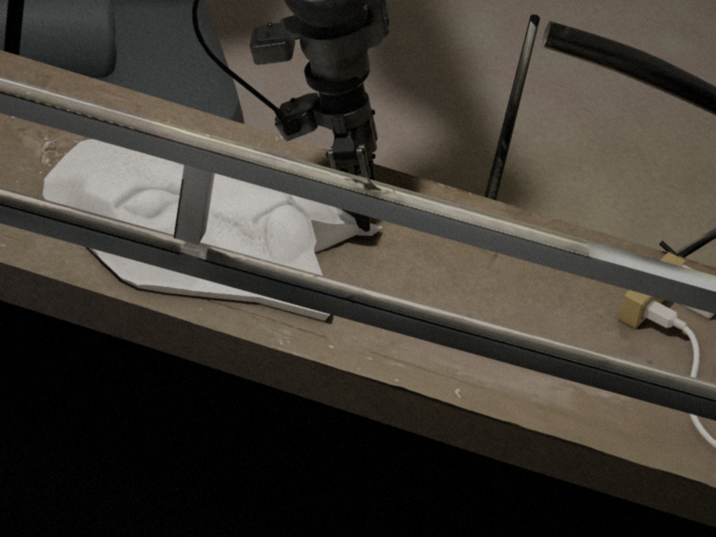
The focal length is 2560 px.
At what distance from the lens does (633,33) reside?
438.5cm

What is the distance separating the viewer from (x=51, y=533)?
294.9 centimetres

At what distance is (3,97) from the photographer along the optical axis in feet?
8.209

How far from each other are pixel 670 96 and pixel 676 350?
1.538 meters

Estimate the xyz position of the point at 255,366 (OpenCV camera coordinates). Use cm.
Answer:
(-10.7, 10.2, 267.6)

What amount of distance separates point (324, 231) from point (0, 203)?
38.4 centimetres

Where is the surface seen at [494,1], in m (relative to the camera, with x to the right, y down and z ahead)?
(0.234, -0.457, 4.395)

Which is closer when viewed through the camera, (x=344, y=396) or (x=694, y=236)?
(x=344, y=396)

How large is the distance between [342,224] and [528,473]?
0.340 metres

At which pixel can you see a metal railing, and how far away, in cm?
(175,255), 255.6 cm

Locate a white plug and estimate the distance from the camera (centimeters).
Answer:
(659, 314), 276.8 centimeters

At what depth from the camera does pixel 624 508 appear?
8.884 feet

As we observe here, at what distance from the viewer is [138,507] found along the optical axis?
2891mm

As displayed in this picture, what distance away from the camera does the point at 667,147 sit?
4.120 m

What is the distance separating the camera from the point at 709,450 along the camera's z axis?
2.637 metres

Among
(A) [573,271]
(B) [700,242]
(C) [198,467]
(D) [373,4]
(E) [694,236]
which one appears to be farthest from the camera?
(E) [694,236]

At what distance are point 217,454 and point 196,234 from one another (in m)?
0.368

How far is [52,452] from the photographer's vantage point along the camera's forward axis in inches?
113.31

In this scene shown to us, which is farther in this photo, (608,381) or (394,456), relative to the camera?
(394,456)
